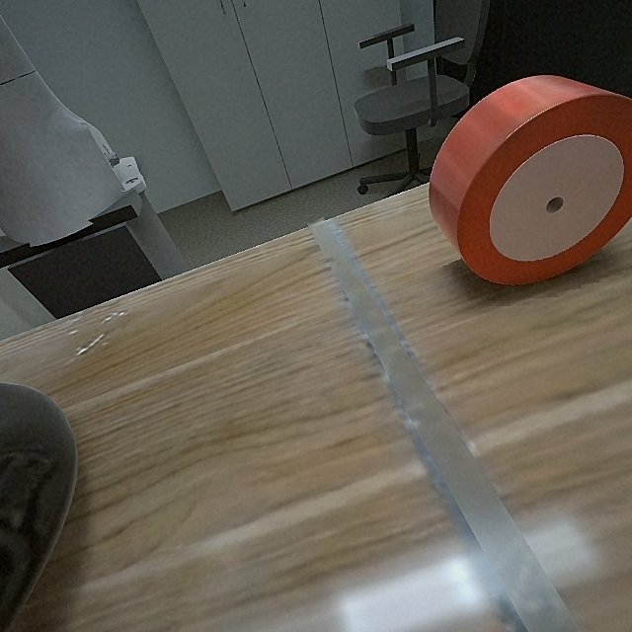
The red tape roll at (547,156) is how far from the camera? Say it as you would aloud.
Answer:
Sixteen centimetres.
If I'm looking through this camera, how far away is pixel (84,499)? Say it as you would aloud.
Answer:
Nineteen centimetres.
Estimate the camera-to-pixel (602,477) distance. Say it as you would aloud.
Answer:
Fourteen centimetres.
